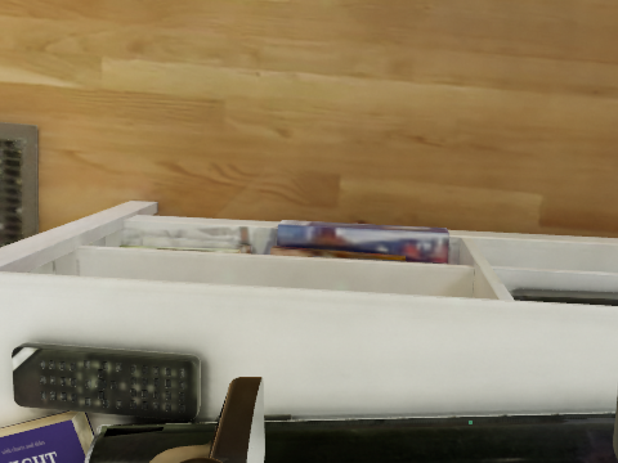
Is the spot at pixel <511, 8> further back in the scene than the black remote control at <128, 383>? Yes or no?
Yes
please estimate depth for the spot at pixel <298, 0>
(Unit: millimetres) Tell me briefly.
Close to 1098mm.
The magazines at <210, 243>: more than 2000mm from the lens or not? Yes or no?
No
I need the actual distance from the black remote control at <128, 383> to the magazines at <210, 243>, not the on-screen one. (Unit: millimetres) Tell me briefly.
Approximately 480mm.
